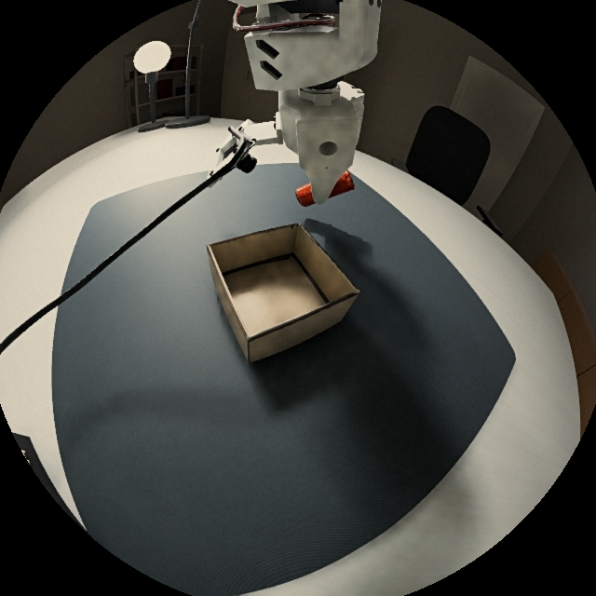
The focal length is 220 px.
(1) How far from the beige cardboard box @ x=257, y=280 is point x=197, y=152? A rough figure will do. Use a full sentence.
Solution: The distance from point x=197, y=152 to the beige cardboard box @ x=257, y=280 is 0.33 metres.
(2) Would you say point x=195, y=250 is behind point x=197, y=152, depth-wise, from the camera's view?
Solution: no
(3) Say the depth of the beige cardboard box @ x=257, y=280. A rough figure will do. Use a full sentence.
Solution: Measured from the camera, the beige cardboard box @ x=257, y=280 is 0.14 metres away.
(4) Point x=259, y=405 — depth? A rough figure will do. Use a full sentence.
Solution: The distance between the lens and point x=259, y=405 is 0.10 metres.
(5) Point x=346, y=61 — depth? A rough figure will do. Use a full sentence.
Solution: The scene depth at point x=346, y=61 is 0.05 metres.
(6) farther from camera: point x=390, y=220 or point x=227, y=254? Use a full sentence.
Solution: Comparing point x=390, y=220 with point x=227, y=254, the object at greater depth is point x=390, y=220.
